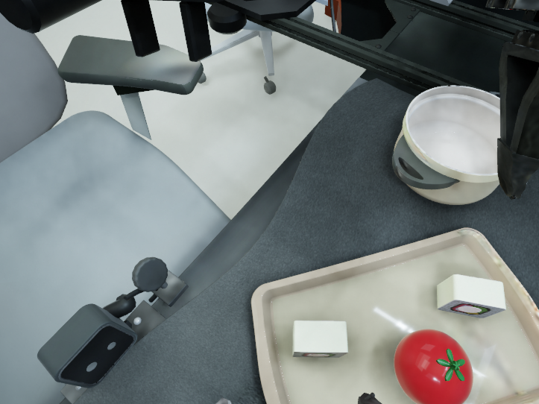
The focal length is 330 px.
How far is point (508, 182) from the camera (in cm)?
18.5
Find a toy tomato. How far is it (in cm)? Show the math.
Location: (437, 358)
Opposite edges: (407, 396), (459, 344)
Size in the image = √((459 - 407)² + (396 - 344)²) = 74 px
Actual size ≈ 4.9 cm
Distance = focal length × actual size / size in the image = 330 × 4.9 / 74 = 21.9 cm
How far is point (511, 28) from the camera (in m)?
0.44
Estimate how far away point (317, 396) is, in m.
0.24
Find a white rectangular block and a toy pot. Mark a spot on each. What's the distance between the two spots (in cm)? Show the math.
White rectangular block: at (317, 339), depth ≈ 22.6 cm
Toy pot: at (452, 154), depth ≈ 35.1 cm
Gap across the image ≈ 21.6 cm
Depth gap = 35.1 - 22.6 = 12.5 cm
Straight-line distance = √(gap across the image² + depth gap²) = √(21.6² + 12.5²) = 25.0 cm
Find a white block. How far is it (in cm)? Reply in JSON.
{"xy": [449, 298], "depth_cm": 24.9}
